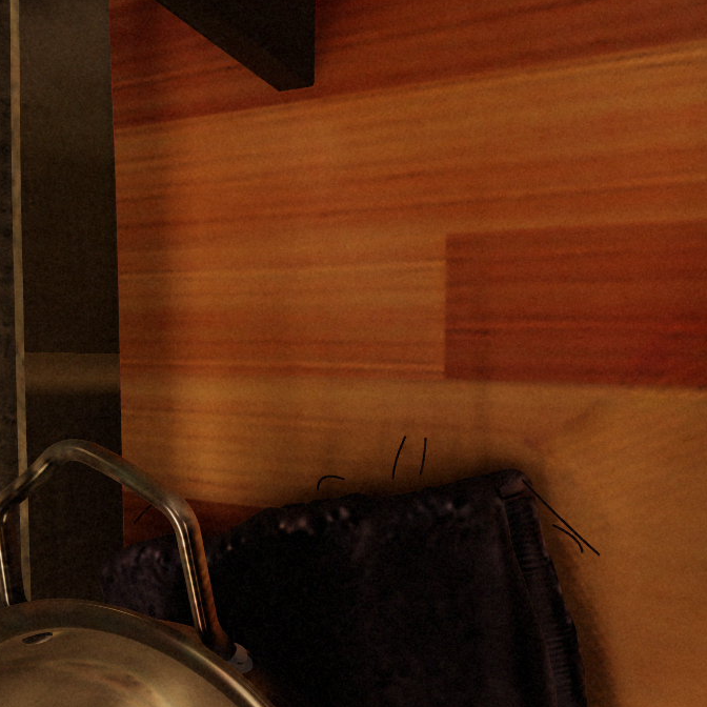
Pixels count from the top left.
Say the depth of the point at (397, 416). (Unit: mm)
135 mm
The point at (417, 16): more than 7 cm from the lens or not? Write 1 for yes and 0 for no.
1
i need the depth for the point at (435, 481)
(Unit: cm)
13.0 cm
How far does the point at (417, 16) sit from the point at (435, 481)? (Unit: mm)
93 mm
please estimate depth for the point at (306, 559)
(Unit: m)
0.127 m
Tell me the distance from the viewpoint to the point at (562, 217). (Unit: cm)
11.8 cm
